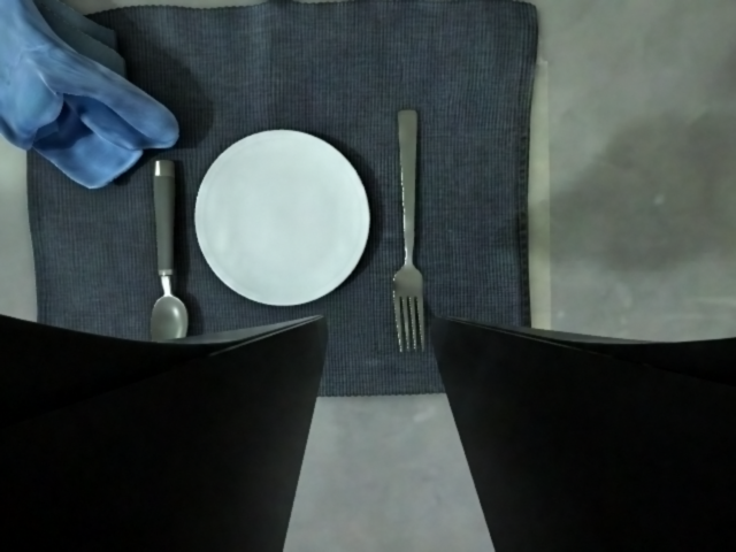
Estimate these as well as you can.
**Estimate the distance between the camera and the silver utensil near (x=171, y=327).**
about 22.5 centimetres

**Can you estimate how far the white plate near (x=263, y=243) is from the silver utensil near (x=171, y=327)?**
about 10.9 centimetres

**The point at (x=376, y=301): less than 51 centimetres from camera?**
yes

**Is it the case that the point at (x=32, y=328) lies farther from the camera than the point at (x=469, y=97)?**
no

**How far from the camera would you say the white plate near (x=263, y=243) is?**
about 21.5 centimetres

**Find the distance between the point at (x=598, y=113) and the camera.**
about 22.3 centimetres

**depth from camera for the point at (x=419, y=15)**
about 21.7 centimetres

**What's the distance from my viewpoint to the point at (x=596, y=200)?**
about 22.6 centimetres

